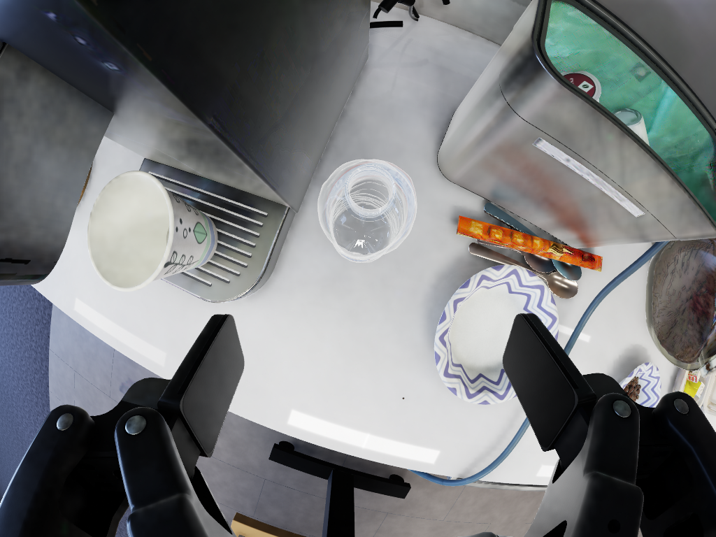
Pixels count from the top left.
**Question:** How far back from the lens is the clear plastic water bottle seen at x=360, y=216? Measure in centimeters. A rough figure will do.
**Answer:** Somewhere near 16 cm.

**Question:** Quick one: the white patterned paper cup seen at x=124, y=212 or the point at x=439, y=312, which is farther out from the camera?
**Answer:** The point at x=439, y=312 is farther.

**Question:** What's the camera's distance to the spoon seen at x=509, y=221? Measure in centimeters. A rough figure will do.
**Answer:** Its depth is about 32 cm.

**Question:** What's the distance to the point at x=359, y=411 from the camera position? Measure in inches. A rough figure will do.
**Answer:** Approximately 13 in.

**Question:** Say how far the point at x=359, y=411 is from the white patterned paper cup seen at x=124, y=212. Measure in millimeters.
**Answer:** My estimate is 317 mm.

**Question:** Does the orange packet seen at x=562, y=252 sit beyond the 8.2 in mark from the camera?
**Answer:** yes

